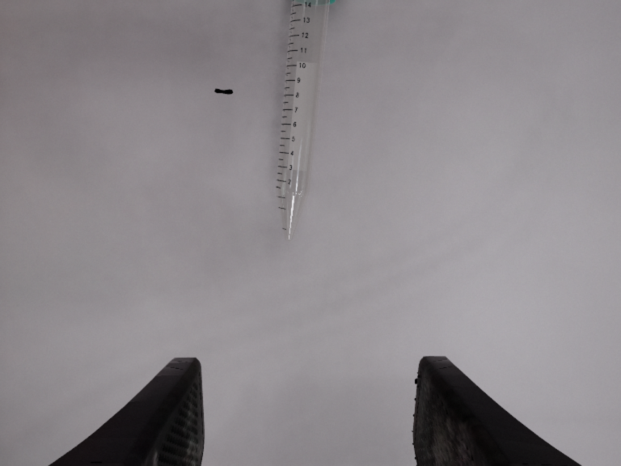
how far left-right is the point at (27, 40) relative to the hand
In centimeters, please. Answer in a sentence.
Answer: With respect to the gripper tips, the lateral displacement of the point at (27, 40) is 12.7 cm to the left.
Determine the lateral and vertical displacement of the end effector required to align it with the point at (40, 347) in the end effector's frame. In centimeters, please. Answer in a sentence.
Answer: The sideways and vertical offset from the gripper's axis to the point at (40, 347) is 13.0 cm to the left and 6.7 cm down.
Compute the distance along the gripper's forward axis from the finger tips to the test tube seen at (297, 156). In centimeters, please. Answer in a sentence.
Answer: Along the tool axis, the test tube seen at (297, 156) sits beyond the tool tip by 13.6 cm.
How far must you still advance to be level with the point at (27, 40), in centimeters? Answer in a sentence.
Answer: In the gripper's forward direction, the gap from the tips to the point at (27, 40) measures 16.5 cm.
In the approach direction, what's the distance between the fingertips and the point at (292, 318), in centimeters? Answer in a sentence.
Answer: The approach depth from the fingertips to the point at (292, 318) is about 13.6 cm.
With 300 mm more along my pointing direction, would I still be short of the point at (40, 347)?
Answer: Nope
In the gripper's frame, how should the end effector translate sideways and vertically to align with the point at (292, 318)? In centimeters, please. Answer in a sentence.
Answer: The alignment correction needed for the point at (292, 318) in the tool frame is 0.7 cm to the left and 5.3 cm down.
